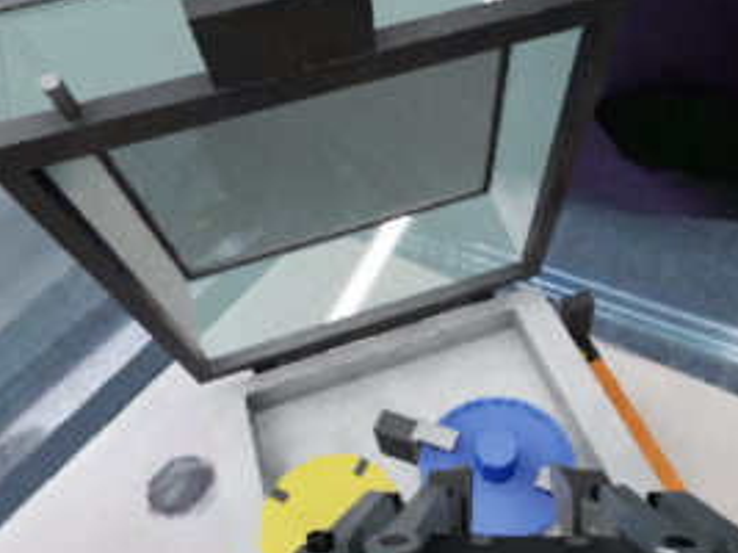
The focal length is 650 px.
(1) i need the depth for point 556,12
Measure in inches. Roughly is fine. Leave out the unit.
Solution: 9
(2) Identify the one closer to the camera: point 498,106 or point 523,17.
Solution: point 523,17
(3) Distance of point 363,76 from the lens (inches)? Roughly is fine. Leave out the unit.
Solution: 9
(4) How far away does point 501,316 sit from the point where this was shot (inches)? Roughly is fine. Leave out the unit.
Solution: 16
